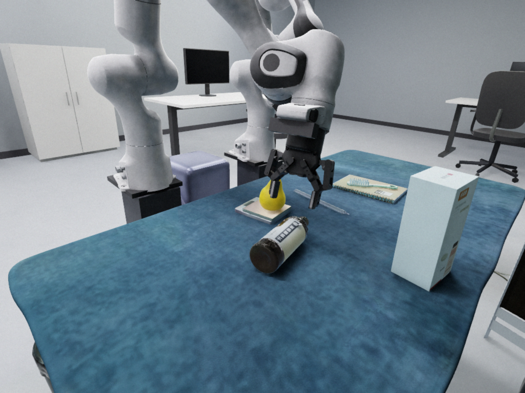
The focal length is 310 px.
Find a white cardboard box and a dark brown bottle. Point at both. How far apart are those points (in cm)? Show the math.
White cardboard box: at (443, 217), depth ≈ 53.0 cm
Dark brown bottle: at (270, 246), depth ≈ 59.4 cm
Gap in the image plane ≈ 30.0 cm
Depth gap = 59.4 - 53.0 = 6.4 cm
Straight-line distance = √(gap in the image plane² + depth gap²) = √(30.0² + 6.4²) = 30.7 cm
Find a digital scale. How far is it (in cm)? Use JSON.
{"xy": [250, 206], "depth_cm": 86.4}
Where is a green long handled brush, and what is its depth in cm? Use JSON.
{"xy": [366, 183], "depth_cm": 106.0}
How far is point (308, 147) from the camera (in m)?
0.602
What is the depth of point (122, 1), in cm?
74.3
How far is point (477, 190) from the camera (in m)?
1.084
